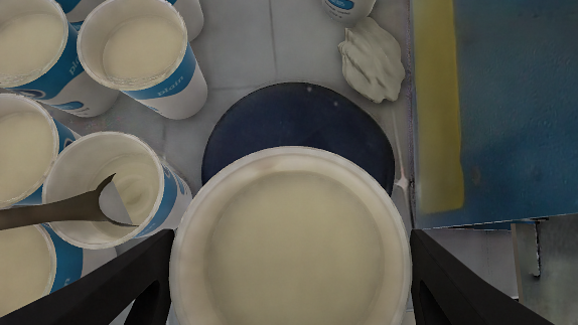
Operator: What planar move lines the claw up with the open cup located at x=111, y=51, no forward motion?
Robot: Shift it 6 inches to the left and 0 inches up.
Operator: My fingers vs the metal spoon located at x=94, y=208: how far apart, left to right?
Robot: Should be 5 inches to the left.
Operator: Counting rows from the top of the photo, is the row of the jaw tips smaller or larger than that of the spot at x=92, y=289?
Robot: The row number is smaller for the jaw tips.
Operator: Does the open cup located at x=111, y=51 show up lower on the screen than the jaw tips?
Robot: No.
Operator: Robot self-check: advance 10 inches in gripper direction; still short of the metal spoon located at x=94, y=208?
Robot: No
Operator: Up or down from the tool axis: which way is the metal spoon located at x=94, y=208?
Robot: To aim directly at the metal spoon located at x=94, y=208, the end effector must shift, in its own frame, down.
